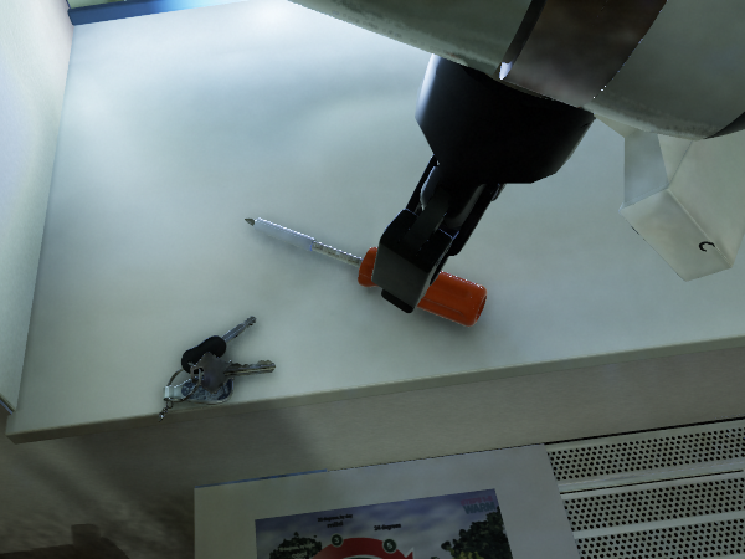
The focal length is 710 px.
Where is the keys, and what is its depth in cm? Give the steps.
Pixel: (204, 386)
Edge pixels: (195, 346), (223, 402)
Size in pixels = sqrt((223 - 195)^2 + (402 - 346)^2) = 63 px
Physical size ≈ 4.3 cm
Depth = focal length * physical size / size in pixels = 710 * 4.3 / 63 = 48.5 cm
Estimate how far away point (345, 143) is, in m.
0.594
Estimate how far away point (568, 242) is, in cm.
51.2
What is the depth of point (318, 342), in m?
0.485
